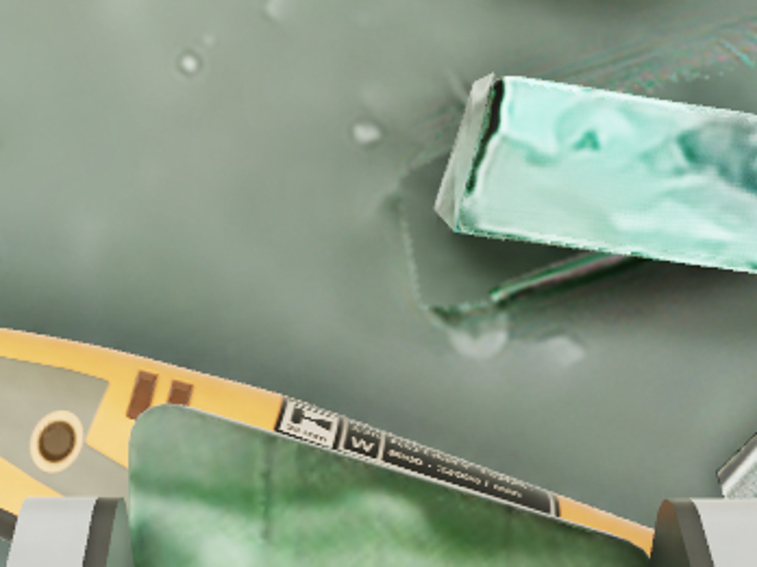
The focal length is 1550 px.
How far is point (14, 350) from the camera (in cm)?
24.0
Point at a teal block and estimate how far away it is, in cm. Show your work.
Pixel: (703, 168)
Edge pixels: (644, 257), (665, 100)
Span in pixels = √((665 − 644)² + (257 − 100)²) = 158 px
True span ≈ 2.4 cm
Depth = focal length × true span ÷ span in pixels = 1550 × 2.4 ÷ 158 = 23.5 cm
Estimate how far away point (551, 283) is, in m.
0.27
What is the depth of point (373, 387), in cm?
27.0
